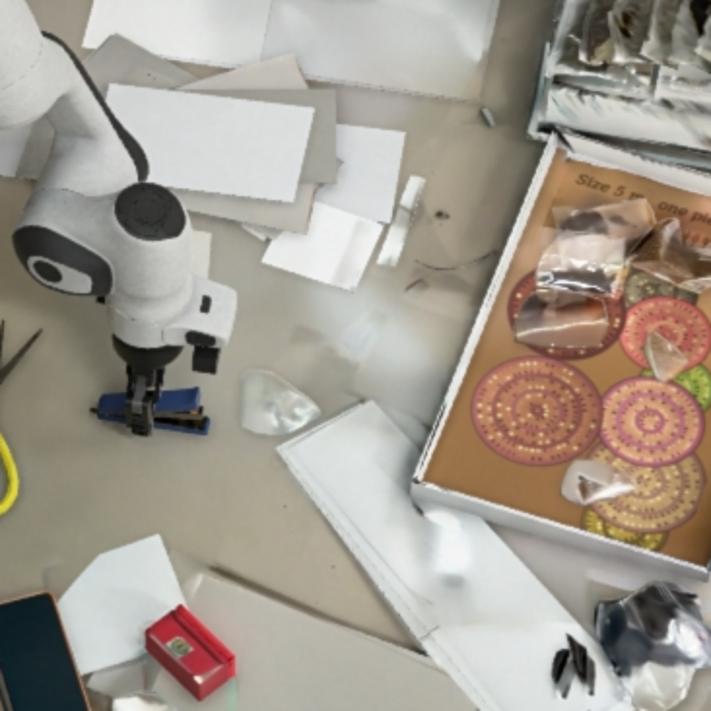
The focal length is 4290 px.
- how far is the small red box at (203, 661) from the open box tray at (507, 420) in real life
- approximately 0.45 metres
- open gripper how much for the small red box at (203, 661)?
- approximately 0.06 metres
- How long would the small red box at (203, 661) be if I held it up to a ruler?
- approximately 0.09 metres
